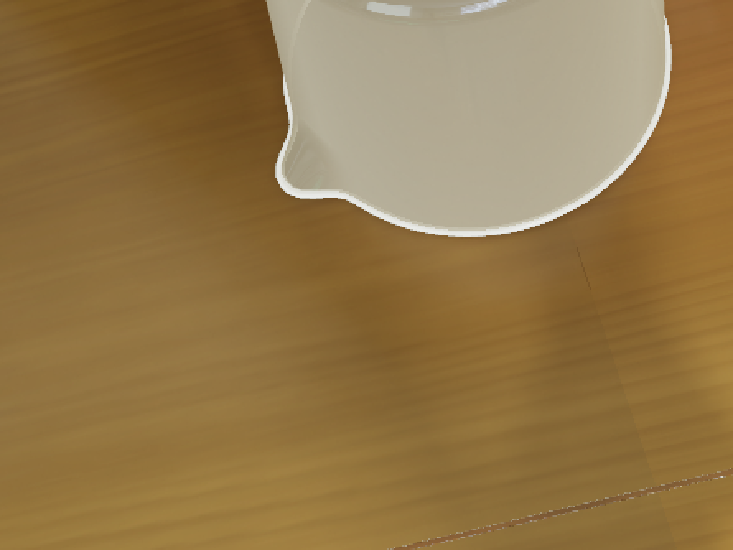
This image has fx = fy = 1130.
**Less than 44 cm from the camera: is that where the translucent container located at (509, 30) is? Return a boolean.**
true

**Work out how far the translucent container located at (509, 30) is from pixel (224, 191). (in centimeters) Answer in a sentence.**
The straight-line distance between the translucent container located at (509, 30) and pixel (224, 191) is 14.6 cm.

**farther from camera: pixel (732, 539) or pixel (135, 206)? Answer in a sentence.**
Seen from the camera, of pixel (732, 539) and pixel (135, 206) the further one is pixel (135, 206).

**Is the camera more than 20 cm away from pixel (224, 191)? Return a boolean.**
true

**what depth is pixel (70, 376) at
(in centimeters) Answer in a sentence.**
Looking through the camera, pixel (70, 376) is about 37.4 cm away.

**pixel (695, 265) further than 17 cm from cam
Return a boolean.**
true

